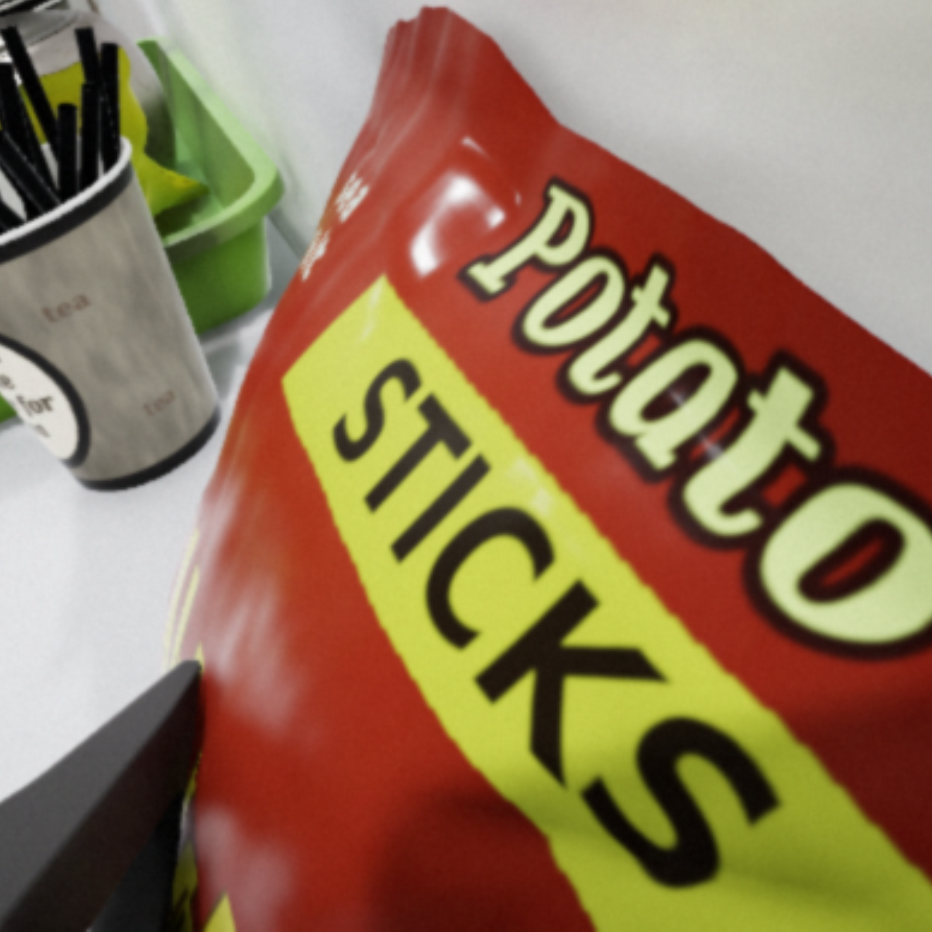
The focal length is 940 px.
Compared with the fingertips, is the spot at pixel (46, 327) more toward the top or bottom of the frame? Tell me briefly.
The spot at pixel (46, 327) is closer to the top edge than the fingertips.
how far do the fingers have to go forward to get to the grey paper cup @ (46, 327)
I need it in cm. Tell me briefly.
14.4 centimetres from the fingertips.
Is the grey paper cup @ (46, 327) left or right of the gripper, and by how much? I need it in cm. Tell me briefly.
It's 9.5 centimetres to the left.
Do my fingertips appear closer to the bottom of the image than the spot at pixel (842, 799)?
No.
